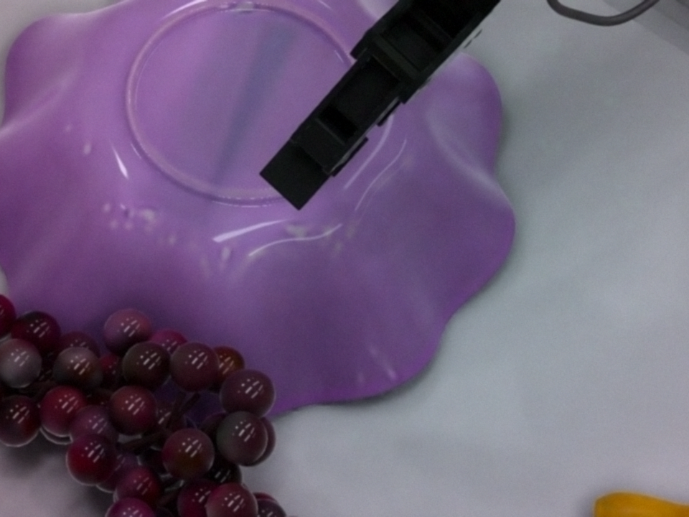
the spot at pixel (329, 280) / the dark red grapes at (35, 400) distance: 11.7 centimetres
the dark red grapes at (35, 400) distance from viewpoint: 88.4 centimetres
depth reading for the spot at pixel (409, 164): 91.4 centimetres
